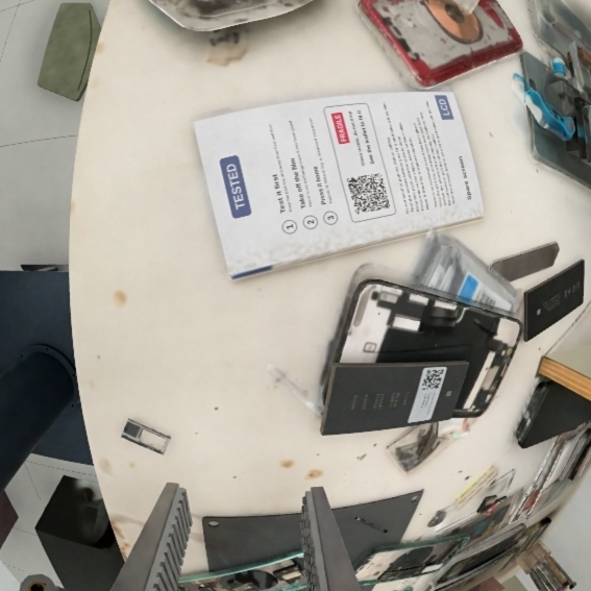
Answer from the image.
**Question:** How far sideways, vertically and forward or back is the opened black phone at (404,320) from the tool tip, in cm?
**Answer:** right 8.8, then up 5.5, then forward 7.9

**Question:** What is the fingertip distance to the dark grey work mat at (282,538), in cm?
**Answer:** 16.4

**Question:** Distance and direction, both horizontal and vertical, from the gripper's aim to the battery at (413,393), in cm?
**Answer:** right 9.9, then up 0.8

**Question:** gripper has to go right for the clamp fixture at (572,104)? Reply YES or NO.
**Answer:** YES

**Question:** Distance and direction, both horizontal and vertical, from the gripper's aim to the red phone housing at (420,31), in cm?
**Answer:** right 11.1, then up 24.4

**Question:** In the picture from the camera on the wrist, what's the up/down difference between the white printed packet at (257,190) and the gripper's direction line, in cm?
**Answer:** up 12.5

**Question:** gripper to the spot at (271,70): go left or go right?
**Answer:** right

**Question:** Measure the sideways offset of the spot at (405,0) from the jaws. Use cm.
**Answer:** right 10.4

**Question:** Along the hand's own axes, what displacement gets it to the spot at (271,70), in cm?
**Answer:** right 1.1, then up 19.5, then forward 7.7

